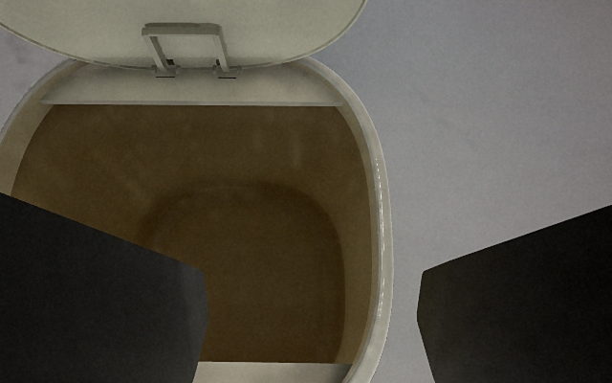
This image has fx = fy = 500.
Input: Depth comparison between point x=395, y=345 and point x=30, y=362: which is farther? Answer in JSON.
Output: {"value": "point x=395, y=345"}
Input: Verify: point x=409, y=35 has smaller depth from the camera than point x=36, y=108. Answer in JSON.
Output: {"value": false}
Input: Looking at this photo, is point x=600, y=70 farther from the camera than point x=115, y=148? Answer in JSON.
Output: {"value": true}
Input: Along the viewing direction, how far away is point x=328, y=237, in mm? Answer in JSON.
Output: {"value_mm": 290}
